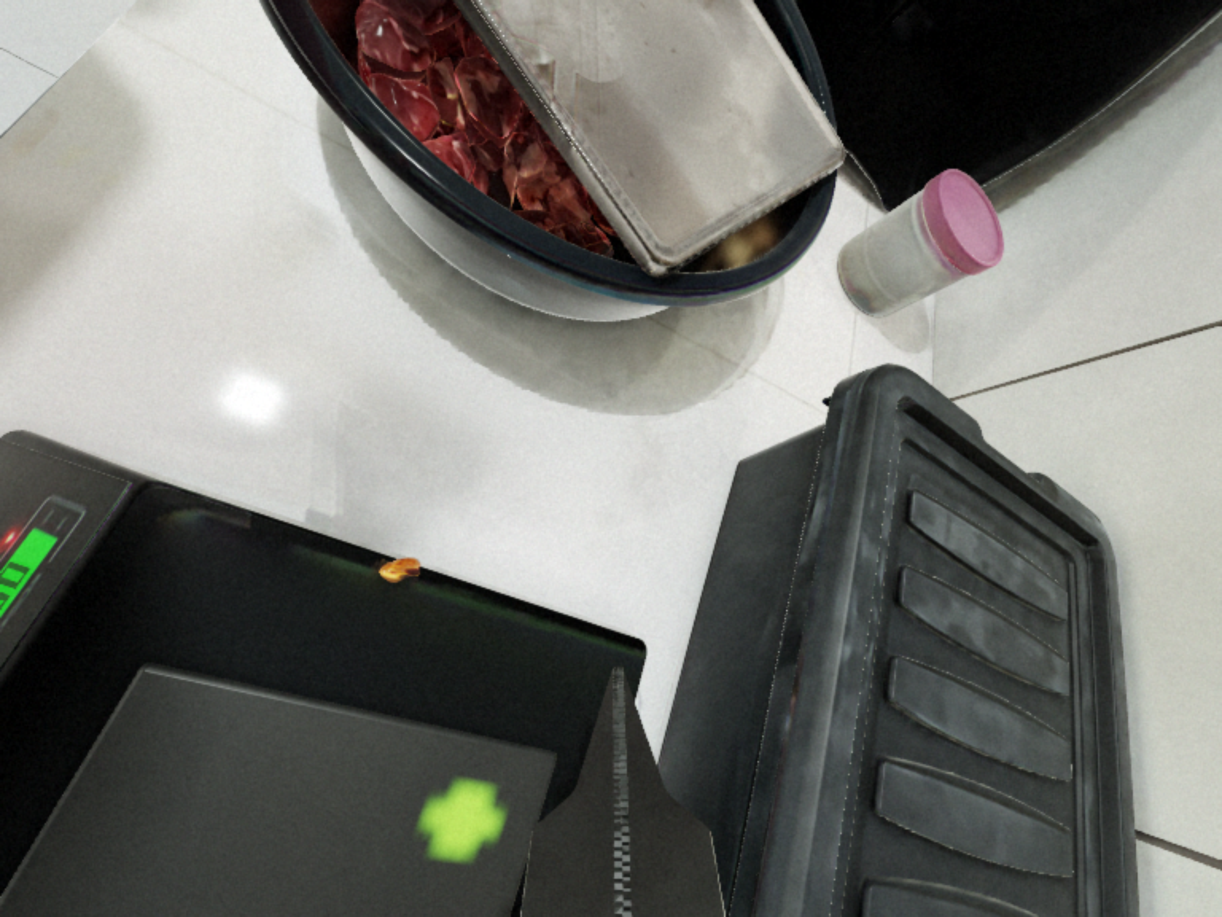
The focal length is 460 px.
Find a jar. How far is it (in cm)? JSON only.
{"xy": [914, 265], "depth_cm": 45.1}
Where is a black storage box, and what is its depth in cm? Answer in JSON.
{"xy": [726, 769], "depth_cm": 25.7}
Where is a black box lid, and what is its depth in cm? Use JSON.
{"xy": [936, 747], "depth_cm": 24.4}
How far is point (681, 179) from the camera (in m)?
0.27
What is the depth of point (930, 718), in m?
0.24
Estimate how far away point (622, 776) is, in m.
0.07
